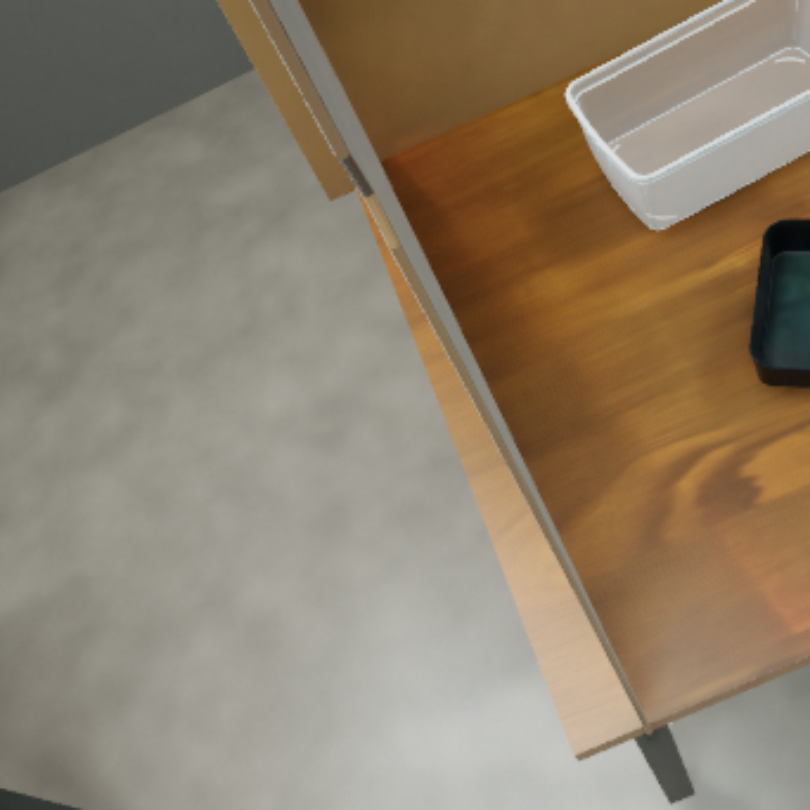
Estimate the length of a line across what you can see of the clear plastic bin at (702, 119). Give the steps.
Actual span ~ 19.9 cm
Opposite edges: (699, 14), (780, 165)
Span in the image = sqrt((780 - 699)**2 + (165 - 14)**2) = 171 px
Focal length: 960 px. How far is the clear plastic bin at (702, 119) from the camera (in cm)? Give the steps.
Depth = focal length * actual span / span in the image = 960 * 19.9 / 171 = 111.7 cm
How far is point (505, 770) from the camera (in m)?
1.622
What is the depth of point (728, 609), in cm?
87.1
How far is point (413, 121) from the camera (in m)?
1.225
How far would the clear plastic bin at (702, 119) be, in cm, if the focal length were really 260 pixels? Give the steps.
Depth = focal length * actual span / span in the image = 260 * 19.9 / 171 = 30.3 cm
